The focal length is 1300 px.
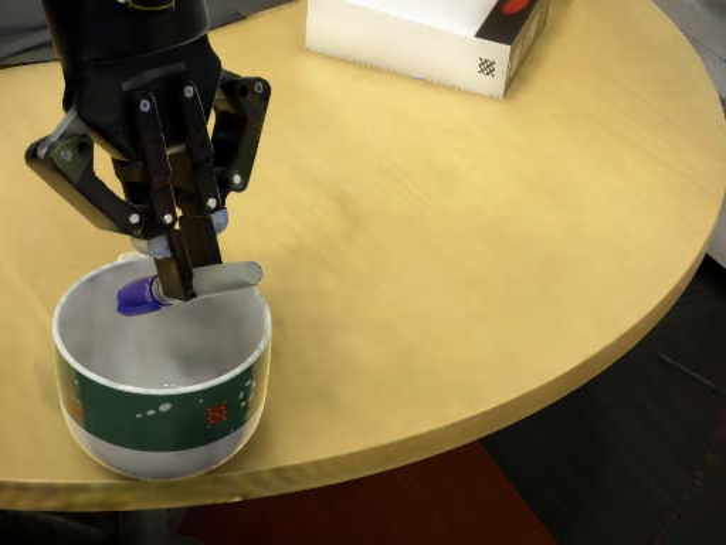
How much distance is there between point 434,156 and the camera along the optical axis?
1.041m

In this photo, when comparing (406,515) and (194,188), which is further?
(406,515)

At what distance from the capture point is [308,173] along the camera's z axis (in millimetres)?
1006

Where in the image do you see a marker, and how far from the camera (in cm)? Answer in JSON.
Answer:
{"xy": [224, 274], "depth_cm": 62.9}

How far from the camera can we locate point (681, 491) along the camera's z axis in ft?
5.851

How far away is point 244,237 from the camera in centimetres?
93.3

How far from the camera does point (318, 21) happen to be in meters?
1.142

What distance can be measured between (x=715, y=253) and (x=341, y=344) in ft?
4.409

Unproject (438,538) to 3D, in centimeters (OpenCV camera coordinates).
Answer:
(9.8, 34.2, 167.7)

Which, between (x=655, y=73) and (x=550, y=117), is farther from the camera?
(x=655, y=73)

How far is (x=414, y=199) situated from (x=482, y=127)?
0.424 feet

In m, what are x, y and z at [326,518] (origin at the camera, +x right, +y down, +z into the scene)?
(-0.047, 0.318, 1.687)

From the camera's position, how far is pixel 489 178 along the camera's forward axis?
102.3 cm

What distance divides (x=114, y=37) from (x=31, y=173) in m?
0.410

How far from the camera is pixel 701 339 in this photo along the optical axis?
6.729 feet

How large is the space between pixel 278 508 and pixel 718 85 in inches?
35.95

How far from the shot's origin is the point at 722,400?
194.0 cm

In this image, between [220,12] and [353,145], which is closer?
[353,145]
